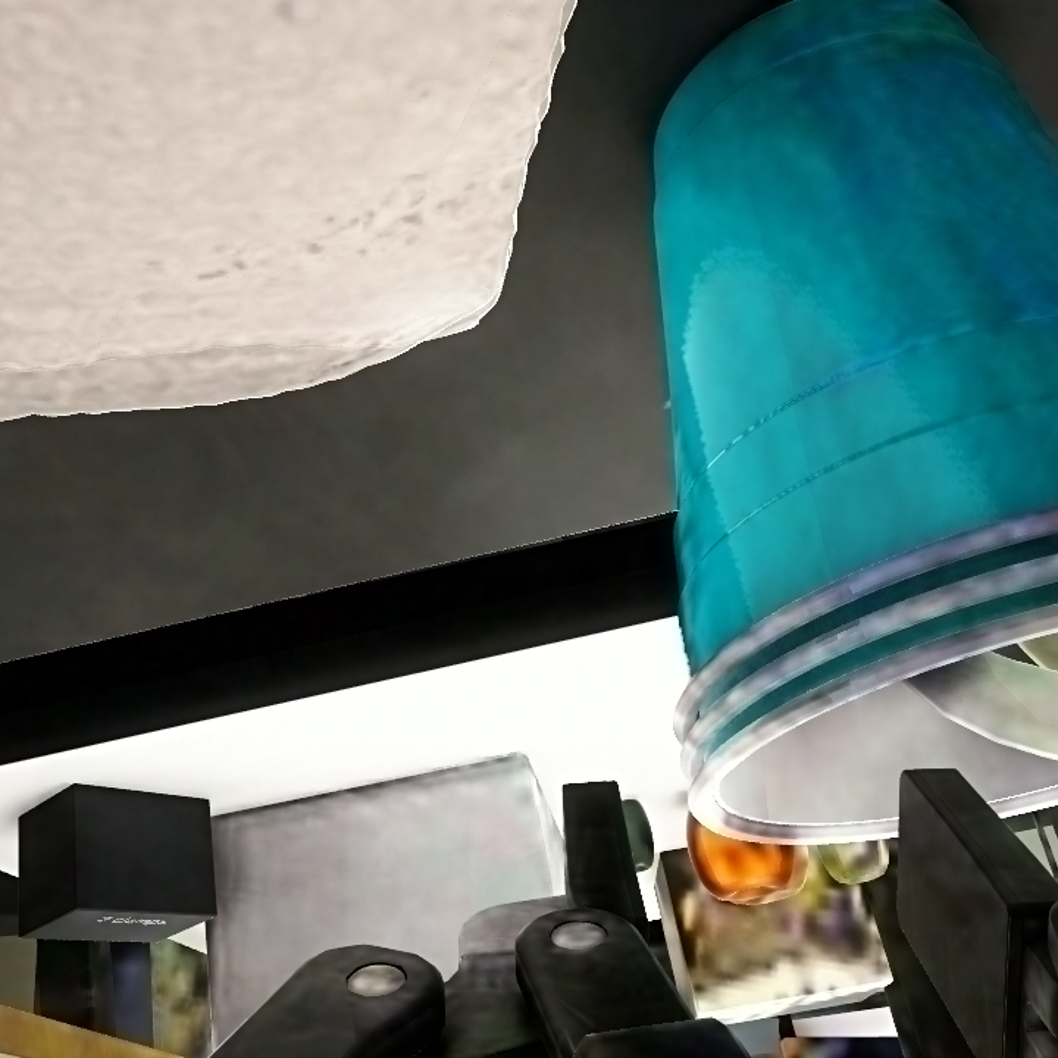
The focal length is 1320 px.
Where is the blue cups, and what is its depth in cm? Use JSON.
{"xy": [858, 212], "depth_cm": 18.8}
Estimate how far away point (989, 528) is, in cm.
15.0
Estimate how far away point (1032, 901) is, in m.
0.130
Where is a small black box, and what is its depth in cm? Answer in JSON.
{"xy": [131, 860], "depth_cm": 75.3}
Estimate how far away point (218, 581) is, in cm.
37.6
